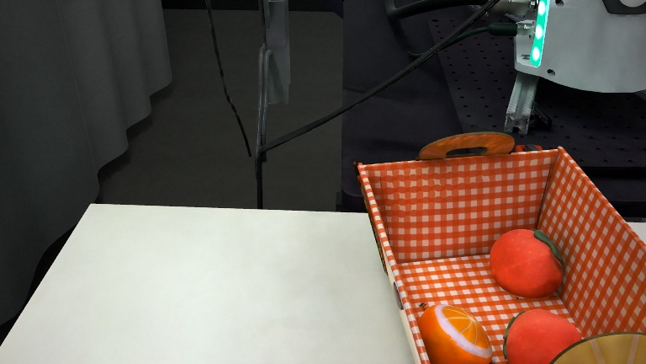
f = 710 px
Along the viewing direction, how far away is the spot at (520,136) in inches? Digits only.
31.1

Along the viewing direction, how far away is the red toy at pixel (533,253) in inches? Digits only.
22.3

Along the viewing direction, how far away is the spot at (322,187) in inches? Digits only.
85.8

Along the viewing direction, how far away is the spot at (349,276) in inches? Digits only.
24.2

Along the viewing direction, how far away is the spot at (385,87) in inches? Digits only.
30.8

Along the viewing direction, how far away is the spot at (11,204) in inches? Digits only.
62.8

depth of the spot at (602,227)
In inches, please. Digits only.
20.8

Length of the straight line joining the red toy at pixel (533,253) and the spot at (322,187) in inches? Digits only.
63.8

